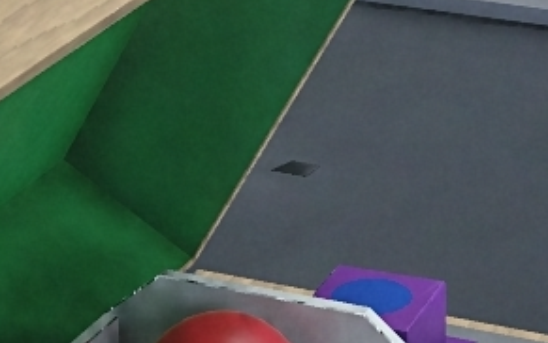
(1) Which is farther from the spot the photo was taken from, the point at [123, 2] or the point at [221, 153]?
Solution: the point at [221, 153]
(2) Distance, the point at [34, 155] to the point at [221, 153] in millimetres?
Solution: 37 mm
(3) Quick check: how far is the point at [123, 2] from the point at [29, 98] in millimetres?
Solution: 136 mm
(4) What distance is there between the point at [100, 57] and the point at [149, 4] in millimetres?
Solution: 15 mm
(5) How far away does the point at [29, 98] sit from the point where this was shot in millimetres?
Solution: 460 mm
